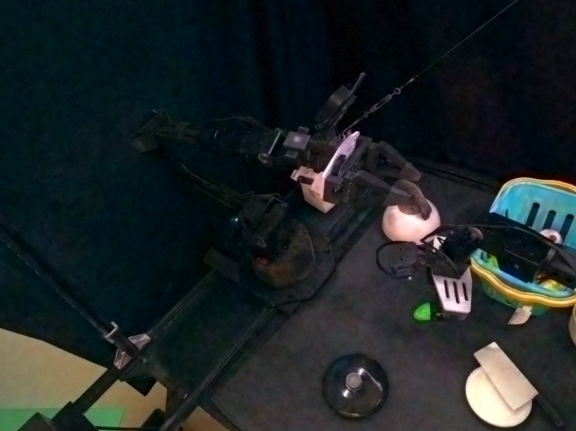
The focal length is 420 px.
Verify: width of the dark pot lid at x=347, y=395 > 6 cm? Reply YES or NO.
YES
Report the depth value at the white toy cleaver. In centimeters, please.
Around 70 cm
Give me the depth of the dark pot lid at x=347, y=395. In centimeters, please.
Around 70 cm
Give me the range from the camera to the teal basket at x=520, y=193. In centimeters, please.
Around 83 cm
